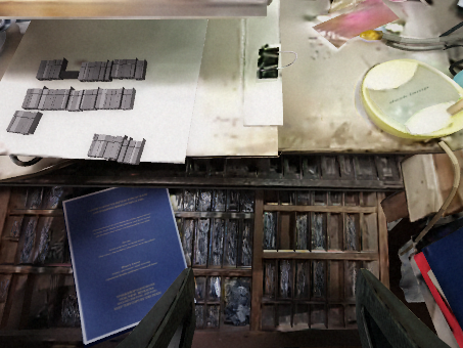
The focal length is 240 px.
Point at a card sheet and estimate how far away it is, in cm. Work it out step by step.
Location: (173, 81)
Endpoints: (0, 82), (196, 91)
Size in the image = √((196 - 0)² + (91 - 82)²) = 196 px
Physical size ≈ 21.1 cm
Depth = focal length · physical size / size in the image = 240 · 21.1 / 196 = 25.8 cm
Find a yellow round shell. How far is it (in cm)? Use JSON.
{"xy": [427, 107], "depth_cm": 34.6}
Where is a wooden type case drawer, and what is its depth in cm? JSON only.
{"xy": [339, 319], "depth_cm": 50.6}
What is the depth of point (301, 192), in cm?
55.2
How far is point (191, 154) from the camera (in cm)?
24.1
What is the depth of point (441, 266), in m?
0.434
